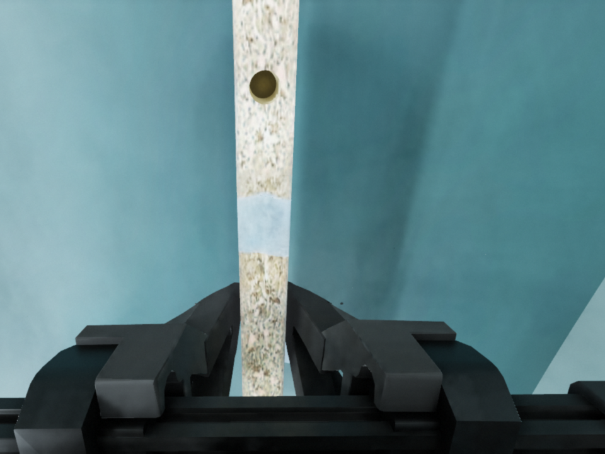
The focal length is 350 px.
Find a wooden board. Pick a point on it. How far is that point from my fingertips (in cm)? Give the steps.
Where the fingertips would meet: at (261, 303), depth ≈ 15.1 cm
Wooden board: at (260, 31), depth ≈ 8.4 cm
Forward = object depth - fingertip depth = 8.4 - 15.1 = -6.7 cm
Right of the fingertips ≈ 0.0 cm
Down from the fingertips ≈ -7.9 cm
Distance = √(forward² + right² + down²) = √((-6.7)² + 0.0² + (-7.9)²) = 10.4 cm
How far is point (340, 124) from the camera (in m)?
0.175
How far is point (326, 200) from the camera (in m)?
0.191
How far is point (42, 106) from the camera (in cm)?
17.3
